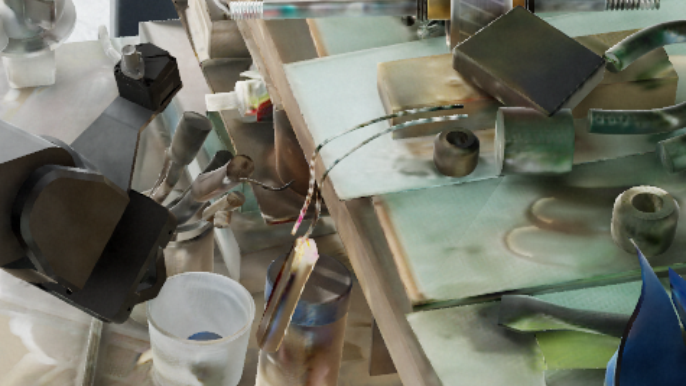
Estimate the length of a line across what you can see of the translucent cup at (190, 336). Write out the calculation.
Real size ≈ 6.0 cm
Opposite edges: (150, 336), (249, 336)
Size in the image = 249 - 150 = 99 px
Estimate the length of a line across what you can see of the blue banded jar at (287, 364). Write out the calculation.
Real size ≈ 4.9 cm
Opposite edges: (258, 360), (339, 371)
Size in the image = sqrt((339 - 258)^2 + (371 - 360)^2) = 82 px
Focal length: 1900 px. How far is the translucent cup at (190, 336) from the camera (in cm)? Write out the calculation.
Depth = focal length * real size / size in the image = 1900 * 6.0 / 99 = 115.2 cm
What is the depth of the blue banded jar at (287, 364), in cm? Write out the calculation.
Depth = focal length * real size / size in the image = 1900 * 4.9 / 82 = 113.5 cm
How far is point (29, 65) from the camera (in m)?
1.422
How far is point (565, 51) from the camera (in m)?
0.757
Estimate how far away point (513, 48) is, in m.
0.759
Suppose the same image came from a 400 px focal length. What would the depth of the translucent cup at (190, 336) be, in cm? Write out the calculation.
Depth = focal length * real size / size in the image = 400 * 6.0 / 99 = 24.2 cm
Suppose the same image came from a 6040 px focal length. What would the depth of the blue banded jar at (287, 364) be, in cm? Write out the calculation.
Depth = focal length * real size / size in the image = 6040 * 4.9 / 82 = 360.9 cm
